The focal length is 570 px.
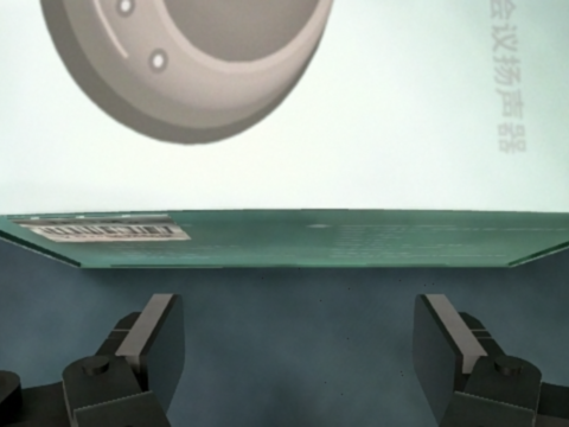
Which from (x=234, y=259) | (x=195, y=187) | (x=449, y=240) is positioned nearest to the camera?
(x=195, y=187)

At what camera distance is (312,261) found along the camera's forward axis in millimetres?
209

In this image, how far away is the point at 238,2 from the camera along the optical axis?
0.13m

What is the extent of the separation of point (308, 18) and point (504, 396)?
0.293ft

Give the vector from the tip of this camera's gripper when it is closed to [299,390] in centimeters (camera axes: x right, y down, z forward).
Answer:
(0.2, 3.3, 5.5)

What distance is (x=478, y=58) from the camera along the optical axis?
130mm

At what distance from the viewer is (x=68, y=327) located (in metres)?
0.21

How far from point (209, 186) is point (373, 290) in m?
0.11

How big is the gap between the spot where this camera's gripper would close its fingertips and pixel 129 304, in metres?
0.09

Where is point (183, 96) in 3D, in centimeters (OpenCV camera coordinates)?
(-2.3, -2.6, 12.9)

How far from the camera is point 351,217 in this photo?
0.14 metres

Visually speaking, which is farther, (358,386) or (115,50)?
(358,386)

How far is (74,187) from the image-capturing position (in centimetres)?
12.6

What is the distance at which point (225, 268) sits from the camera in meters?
0.22

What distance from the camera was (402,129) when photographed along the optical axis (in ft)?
0.41

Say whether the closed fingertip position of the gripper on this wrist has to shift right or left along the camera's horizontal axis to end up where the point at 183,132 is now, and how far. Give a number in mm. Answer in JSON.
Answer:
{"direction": "left", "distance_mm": 26}

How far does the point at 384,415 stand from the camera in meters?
0.21

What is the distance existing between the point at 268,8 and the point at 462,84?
0.05 meters

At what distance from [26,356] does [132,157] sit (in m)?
0.12

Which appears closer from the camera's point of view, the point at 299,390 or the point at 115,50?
the point at 115,50

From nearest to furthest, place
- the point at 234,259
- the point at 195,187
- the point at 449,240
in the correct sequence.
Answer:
the point at 195,187 < the point at 449,240 < the point at 234,259

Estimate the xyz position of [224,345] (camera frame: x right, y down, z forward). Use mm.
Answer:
(-22, 49, 212)

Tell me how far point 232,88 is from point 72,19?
0.137 ft

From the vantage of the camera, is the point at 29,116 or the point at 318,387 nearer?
the point at 29,116

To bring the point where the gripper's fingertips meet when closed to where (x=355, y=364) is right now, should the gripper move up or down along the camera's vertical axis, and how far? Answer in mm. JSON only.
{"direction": "down", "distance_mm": 24}

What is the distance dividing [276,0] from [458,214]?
0.06 m

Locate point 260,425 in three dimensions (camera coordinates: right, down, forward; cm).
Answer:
(-0.9, 7.6, 20.7)
